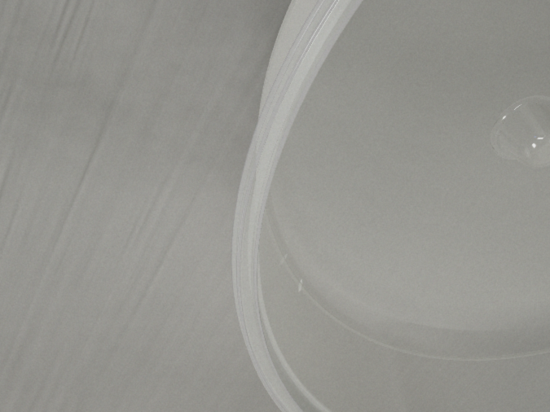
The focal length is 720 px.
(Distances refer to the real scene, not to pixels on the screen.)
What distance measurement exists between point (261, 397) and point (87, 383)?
7.3 centimetres

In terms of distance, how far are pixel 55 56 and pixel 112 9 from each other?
0.021 meters

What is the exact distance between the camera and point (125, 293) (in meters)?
0.254

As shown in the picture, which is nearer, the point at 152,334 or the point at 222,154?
the point at 222,154

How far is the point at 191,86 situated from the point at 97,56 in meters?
0.028

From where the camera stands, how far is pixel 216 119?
0.711 feet

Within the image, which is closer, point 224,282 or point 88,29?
point 88,29

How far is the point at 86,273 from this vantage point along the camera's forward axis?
0.244 metres

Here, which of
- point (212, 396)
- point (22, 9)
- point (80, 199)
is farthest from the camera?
point (212, 396)

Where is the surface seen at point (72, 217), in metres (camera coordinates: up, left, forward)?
(-0.004, 0.064, 0.229)

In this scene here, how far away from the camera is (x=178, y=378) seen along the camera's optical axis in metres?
0.288

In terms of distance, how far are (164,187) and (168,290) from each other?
0.046 m

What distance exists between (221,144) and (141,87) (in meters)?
0.031

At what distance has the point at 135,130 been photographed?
21.4 cm

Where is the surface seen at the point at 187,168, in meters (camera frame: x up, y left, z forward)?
(0.012, 0.028, 0.226)

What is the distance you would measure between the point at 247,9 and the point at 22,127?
0.072 m

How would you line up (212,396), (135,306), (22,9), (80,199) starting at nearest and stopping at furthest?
(22,9) → (80,199) → (135,306) → (212,396)

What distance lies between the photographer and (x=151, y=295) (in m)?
0.257

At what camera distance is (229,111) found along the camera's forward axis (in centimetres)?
21.6

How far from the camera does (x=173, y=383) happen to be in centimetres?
28.9

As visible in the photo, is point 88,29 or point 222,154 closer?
point 88,29

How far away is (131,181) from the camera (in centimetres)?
22.5

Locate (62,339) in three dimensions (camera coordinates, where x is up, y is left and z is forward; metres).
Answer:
(-0.048, 0.077, 0.261)
